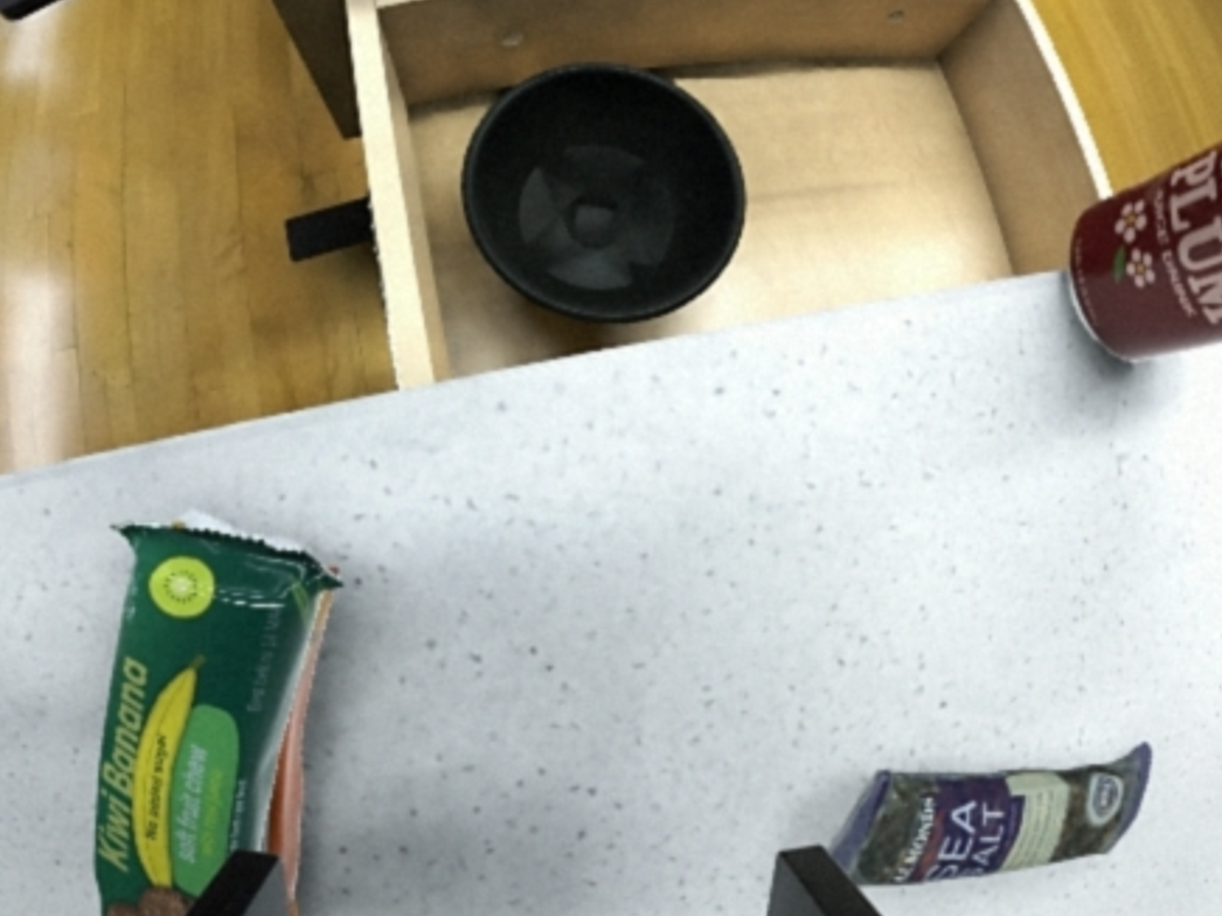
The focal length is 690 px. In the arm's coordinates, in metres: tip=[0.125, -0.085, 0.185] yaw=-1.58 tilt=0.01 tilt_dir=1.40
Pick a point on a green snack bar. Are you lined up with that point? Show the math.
Green snack bar: at (212, 672)
Where the gripper would land: (524, 712)
Offset right in the image ≈ -0.064 m
Offset up in the image ≈ 0.023 m
Image right, in the arm's axes = (cos(yaw), sin(yaw)) = (cos(-1.58), sin(-1.58)) = (-0.009, -1.000)
Image up, in the arm's axes = (-sin(yaw), cos(yaw)) = (1.000, -0.009)
Move = offset right × image right + offset up × image up = -0.064 × (-0.009, -1.000) + 0.023 × (1.000, -0.009) = (0.024, 0.064) m
Goal = tip + move = (0.125, -0.085) + (0.024, 0.064) = (0.149, -0.021) m
Length of the move = √(0.024² + 0.064²) = 0.068 m
Lined up (within 0.02 m)? 0.068 ≥ 0.02, so no
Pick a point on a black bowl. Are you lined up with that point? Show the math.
Black bowl: at (622, 167)
Where the gripper would land: (524, 712)
Offset right in the image ≈ 0.050 m
Offset up in the image ≈ 0.212 m
Image right, in the arm's axes = (cos(yaw), sin(yaw)) = (cos(-1.58), sin(-1.58)) = (-0.009, -1.000)
Image up, in the arm's axes = (-sin(yaw), cos(yaw)) = (1.000, -0.009)
Move = offset right × image right + offset up × image up = 0.050 × (-0.009, -1.000) + 0.212 × (1.000, -0.009) = (0.212, -0.052) m
Goal = tip + move = (0.125, -0.085) + (0.212, -0.052) = (0.337, -0.137) m
Length of the move = √(0.212² + (-0.052)²) = 0.218 m
Lined up (within 0.02 m)? 0.218 ≥ 0.02, so no
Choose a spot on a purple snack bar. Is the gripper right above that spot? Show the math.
Purple snack bar: at (1054, 807)
Where the gripper would land: (524, 712)
Offset right in the image ≈ 0.175 m
Offset up in the image ≈ -0.051 m
Image right, in the arm's axes = (cos(yaw), sin(yaw)) = (cos(-1.58), sin(-1.58)) = (-0.009, -1.000)
Image up, in the arm's axes = (-sin(yaw), cos(yaw)) = (1.000, -0.009)
Move = offset right × image right + offset up × image up = 0.175 × (-0.009, -1.000) + (-0.051) × (1.000, -0.009) = (-0.053, -0.175) m
Goal = tip + move = (0.125, -0.085) + (-0.053, -0.175) = (0.072, -0.260) m
Length of the move = √((-0.053)² + (-0.175)²) = 0.183 m
Lined up (within 0.02 m)? 0.183 ≥ 0.02, so no
